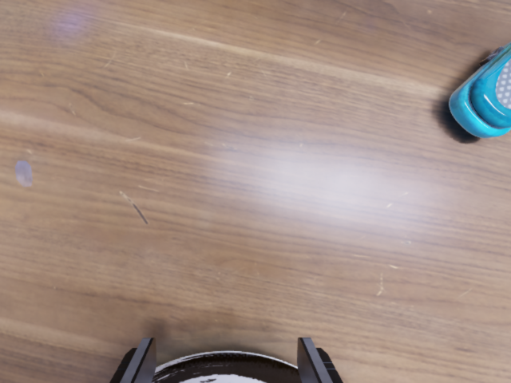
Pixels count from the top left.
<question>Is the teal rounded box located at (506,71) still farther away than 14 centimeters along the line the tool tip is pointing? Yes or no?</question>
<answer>No</answer>
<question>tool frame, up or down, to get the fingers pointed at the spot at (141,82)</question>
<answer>In gripper coordinates, pointing straight at the spot at (141,82) requires the gripper to move up.</answer>
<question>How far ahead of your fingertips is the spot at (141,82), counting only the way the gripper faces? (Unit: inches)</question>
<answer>It's 3.5 inches.</answer>
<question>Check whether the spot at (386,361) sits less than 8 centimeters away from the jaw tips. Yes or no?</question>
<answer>No</answer>
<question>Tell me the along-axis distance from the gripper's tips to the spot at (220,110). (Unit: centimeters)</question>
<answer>8.4 centimeters along the approach axis.</answer>
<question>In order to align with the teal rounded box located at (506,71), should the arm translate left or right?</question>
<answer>It's right for the teal rounded box located at (506,71).</answer>
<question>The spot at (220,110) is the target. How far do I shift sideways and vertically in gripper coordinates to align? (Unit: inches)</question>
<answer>To line the gripper up with the spot at (220,110) in its own frame, it should move 0.2 inches to the left and 6.4 inches up.</answer>
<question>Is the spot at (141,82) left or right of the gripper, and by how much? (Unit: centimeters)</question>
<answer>For the spot at (141,82): 7.9 centimeters to the left.</answer>
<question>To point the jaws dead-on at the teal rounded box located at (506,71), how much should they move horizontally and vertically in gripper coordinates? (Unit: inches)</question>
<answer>The in-plane displacement from the gripper axis to the teal rounded box located at (506,71) amounts to 8.7 inches to the right and 7.4 inches up.</answer>
